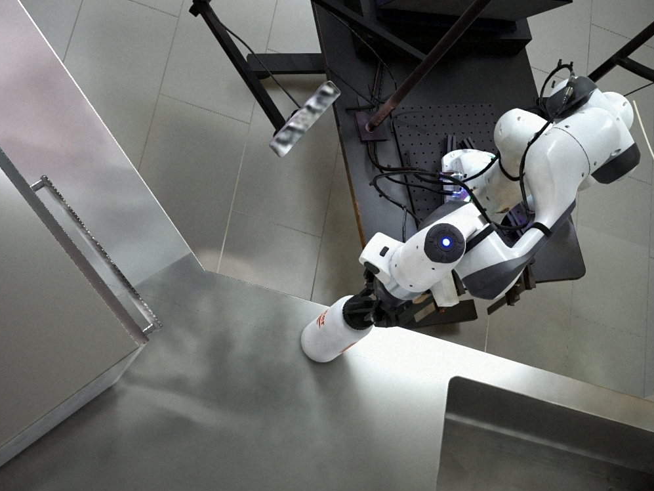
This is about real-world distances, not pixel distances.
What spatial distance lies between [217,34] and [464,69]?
36.13 inches

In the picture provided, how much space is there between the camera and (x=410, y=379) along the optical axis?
2.364 metres

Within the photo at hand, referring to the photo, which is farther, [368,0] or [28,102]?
[368,0]

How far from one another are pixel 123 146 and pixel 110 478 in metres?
1.389

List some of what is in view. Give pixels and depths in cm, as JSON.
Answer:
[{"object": "white water bottle", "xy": [335, 338], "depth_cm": 215.5}]

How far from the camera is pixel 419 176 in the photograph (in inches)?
103.82

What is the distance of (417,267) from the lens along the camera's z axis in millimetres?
1780

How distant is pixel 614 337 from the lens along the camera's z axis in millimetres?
3618

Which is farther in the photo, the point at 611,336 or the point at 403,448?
the point at 611,336

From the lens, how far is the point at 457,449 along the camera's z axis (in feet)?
8.606

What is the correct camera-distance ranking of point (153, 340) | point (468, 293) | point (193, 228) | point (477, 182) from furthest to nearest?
point (468, 293) → point (193, 228) → point (477, 182) → point (153, 340)

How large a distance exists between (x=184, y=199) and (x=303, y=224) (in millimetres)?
380

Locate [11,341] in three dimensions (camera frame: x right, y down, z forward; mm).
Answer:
(-518, 158, 1760)

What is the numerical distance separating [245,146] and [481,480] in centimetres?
131.8

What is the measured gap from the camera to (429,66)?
237.5cm

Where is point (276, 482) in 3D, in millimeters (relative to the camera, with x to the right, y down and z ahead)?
(-102, 481, 2175)

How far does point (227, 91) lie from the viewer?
341.1cm

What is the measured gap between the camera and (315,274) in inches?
129.84
